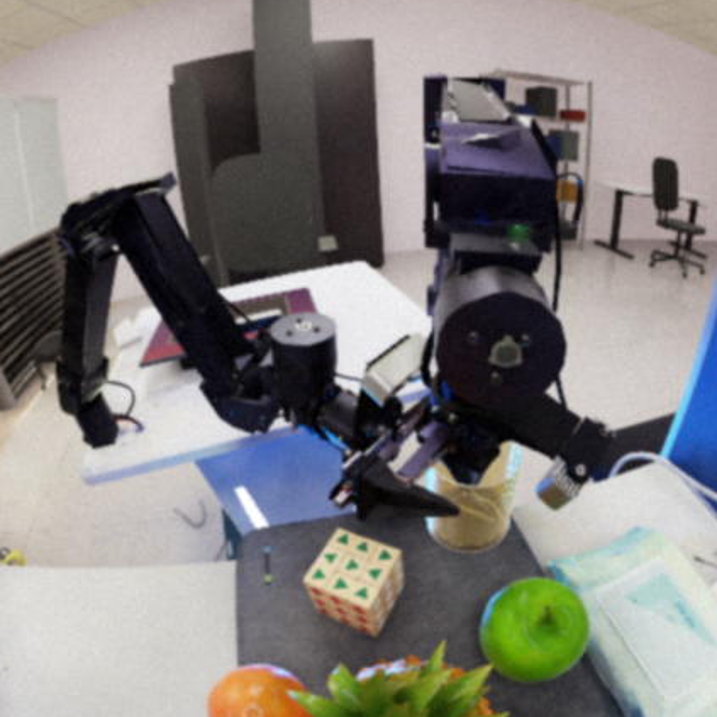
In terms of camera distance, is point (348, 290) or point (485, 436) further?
point (348, 290)

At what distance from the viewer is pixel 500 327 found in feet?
0.566

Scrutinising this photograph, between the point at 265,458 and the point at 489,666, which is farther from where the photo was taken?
the point at 265,458

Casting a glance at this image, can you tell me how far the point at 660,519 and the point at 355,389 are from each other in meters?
0.469

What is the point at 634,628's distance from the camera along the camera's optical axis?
0.224m

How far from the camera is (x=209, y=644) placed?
12.33 inches

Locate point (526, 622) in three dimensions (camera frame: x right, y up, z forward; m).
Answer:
(0.103, -0.172, 0.218)

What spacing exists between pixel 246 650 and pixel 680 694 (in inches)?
13.57

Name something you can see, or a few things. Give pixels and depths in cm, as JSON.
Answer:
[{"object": "puzzle cube", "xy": [373, 580], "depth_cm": 28.1}, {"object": "green apple", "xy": [516, 643], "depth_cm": 21.2}]

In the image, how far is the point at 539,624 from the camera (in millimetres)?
219

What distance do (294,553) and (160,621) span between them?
16.5cm

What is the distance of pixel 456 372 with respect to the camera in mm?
187

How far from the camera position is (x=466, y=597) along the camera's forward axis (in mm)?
308

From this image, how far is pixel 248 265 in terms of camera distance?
1.942m

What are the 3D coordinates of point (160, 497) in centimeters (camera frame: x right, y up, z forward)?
(-80.0, -53.4, 148.3)

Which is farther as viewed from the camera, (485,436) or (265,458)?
(265,458)

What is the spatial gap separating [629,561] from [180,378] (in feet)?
2.452

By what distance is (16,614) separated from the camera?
319 millimetres
